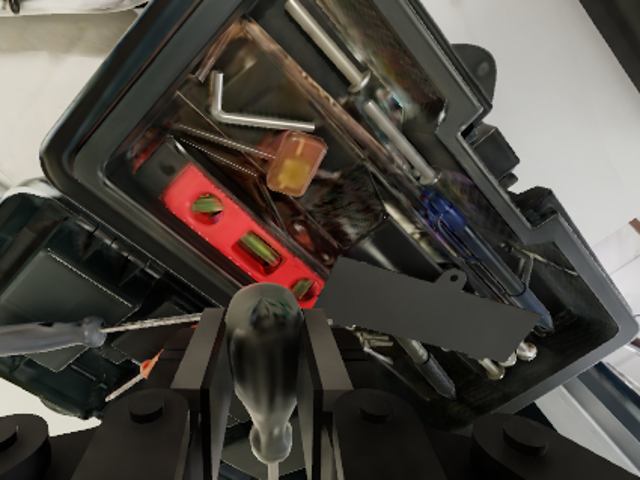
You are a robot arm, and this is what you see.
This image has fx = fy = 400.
how far away is the grey blue screwdriver at (x=94, y=328) from the camera in this shot
[A] 31.7 in
[B] 12.9 in
[C] 20.2 in
[D] 8.3 in
[D] 8.3 in
the small black screwdriver at (x=252, y=364) or the red spirit level at (x=192, y=190) nearer to camera
[A] the red spirit level
[B] the small black screwdriver
[B] the small black screwdriver
How much distance separates the camera from the spot at (x=193, y=176)?
[A] 12.4 in
[B] 7.0 in
[B] 7.0 in
How far back from the lens is the dark grey rectangular plate at (x=470, y=319)?
[A] 1.9 in
[B] 7.8 in
[C] 3.9 in
[B] 7.8 in
If I'm looking through this camera, how far away is the spot at (x=6, y=339)?
[A] 72.1 in
[B] 8.3 in
[C] 35.1 in
[D] 17.1 in
[B] 8.3 in
